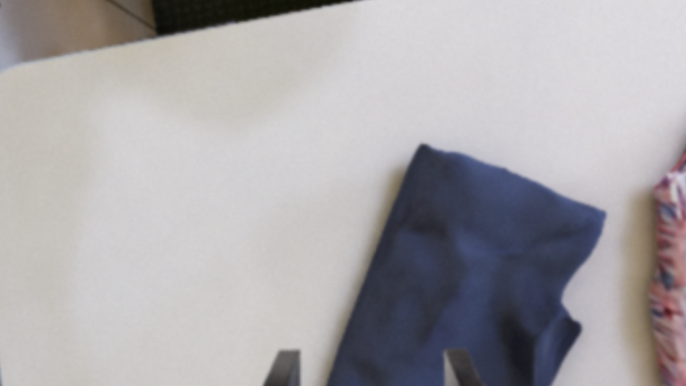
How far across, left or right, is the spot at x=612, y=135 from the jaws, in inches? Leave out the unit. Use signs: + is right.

+6.9

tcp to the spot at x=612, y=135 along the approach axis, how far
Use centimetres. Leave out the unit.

18.3

